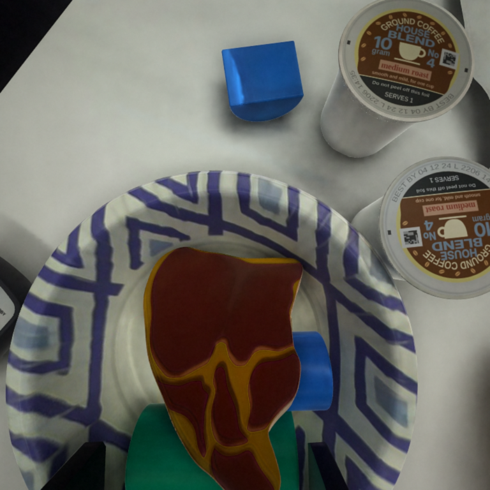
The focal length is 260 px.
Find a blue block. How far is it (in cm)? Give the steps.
Position in the image: (266, 82)
Opposite edges: (227, 87), (300, 77)
Size in the image = sqrt((300 - 227)^2 + (87 - 77)^2) = 74 px
Physical size: about 3.5 cm
Distance = focal length * physical size / size in the image = 260 * 3.5 / 74 = 12.3 cm
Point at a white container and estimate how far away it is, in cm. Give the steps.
Position in the image: (365, 106)
Opposite edges: (355, 14), (416, 122)
Size in the image = sqrt((416 - 355)^2 + (122 - 14)^2) = 124 px
Physical size: about 4.7 cm
Distance = focal length * physical size / size in the image = 260 * 4.7 / 124 = 9.9 cm
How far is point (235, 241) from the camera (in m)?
0.124
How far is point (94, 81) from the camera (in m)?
0.142
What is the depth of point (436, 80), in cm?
9.4
